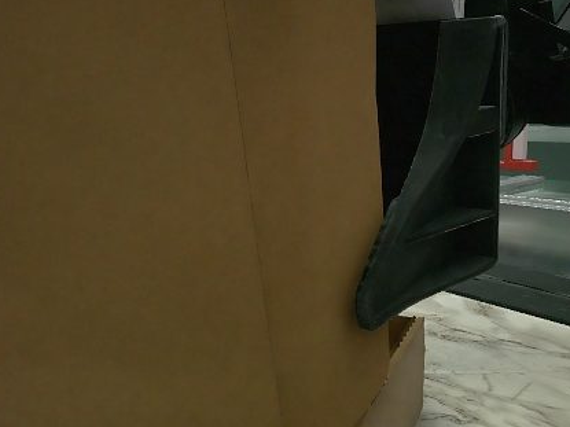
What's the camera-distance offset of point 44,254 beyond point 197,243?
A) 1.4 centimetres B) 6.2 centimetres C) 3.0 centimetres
C
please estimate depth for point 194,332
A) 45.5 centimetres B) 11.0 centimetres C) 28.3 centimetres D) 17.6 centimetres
D
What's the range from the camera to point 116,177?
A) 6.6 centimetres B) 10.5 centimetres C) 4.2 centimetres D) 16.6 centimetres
D
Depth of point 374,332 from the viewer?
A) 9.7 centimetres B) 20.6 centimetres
B
